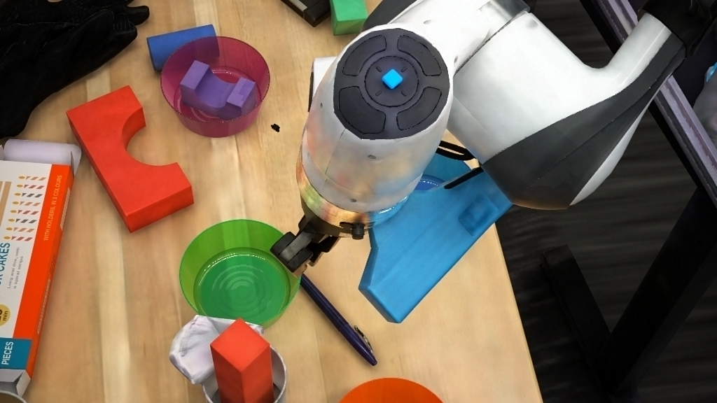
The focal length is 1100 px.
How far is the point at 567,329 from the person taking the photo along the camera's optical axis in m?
2.19

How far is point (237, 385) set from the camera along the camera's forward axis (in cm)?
94.9

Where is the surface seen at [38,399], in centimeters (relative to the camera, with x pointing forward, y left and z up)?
(105.3, 30.6, -19.0)

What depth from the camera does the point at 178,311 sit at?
1108 mm

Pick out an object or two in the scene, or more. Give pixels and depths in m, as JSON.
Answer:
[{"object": "red block", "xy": [103, 144], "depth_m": 1.163}, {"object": "dark purple pen", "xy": [331, 311], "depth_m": 1.103}, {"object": "purple block", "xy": [219, 97], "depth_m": 1.222}]

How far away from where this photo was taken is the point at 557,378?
2.13 meters

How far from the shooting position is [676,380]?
213.9 centimetres

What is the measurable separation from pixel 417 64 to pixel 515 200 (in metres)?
0.13

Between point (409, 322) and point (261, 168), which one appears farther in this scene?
point (261, 168)

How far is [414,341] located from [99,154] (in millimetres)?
383

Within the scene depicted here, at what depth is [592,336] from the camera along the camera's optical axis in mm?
2120

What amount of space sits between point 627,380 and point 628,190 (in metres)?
0.51

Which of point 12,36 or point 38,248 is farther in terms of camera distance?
point 12,36

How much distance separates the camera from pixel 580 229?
2.31m

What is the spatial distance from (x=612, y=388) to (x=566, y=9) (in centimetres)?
104.7

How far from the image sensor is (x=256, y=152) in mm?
1212

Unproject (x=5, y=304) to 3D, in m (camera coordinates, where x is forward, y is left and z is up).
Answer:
(1.073, 0.344, -0.101)

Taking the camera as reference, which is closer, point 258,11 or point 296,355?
point 296,355
